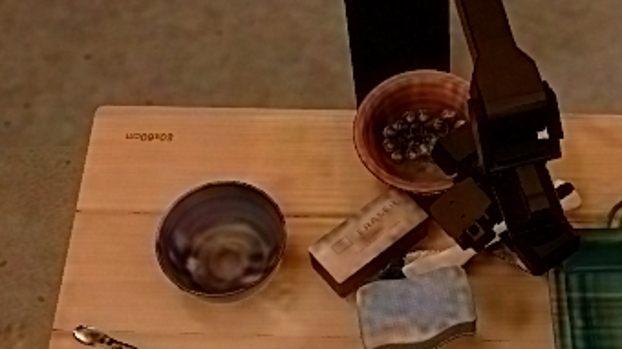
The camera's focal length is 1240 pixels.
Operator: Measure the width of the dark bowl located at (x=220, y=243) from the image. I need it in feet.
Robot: 0.5ft
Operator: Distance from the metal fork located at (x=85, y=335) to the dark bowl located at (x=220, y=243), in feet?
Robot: 0.6ft
